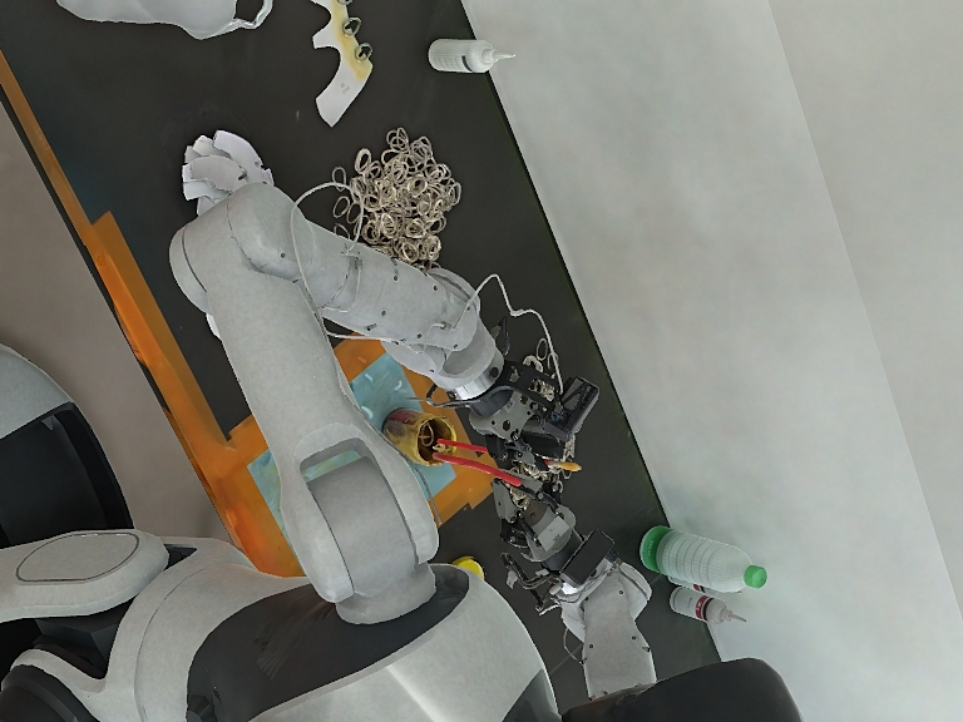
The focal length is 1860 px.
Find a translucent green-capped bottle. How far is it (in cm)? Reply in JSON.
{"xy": [696, 565], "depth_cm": 257.9}
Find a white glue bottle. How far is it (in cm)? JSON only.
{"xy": [455, 52], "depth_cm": 228.0}
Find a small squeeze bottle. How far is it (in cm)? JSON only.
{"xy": [697, 607], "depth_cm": 268.8}
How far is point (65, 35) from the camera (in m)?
2.015
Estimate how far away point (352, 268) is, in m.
1.859
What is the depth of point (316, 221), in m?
2.253
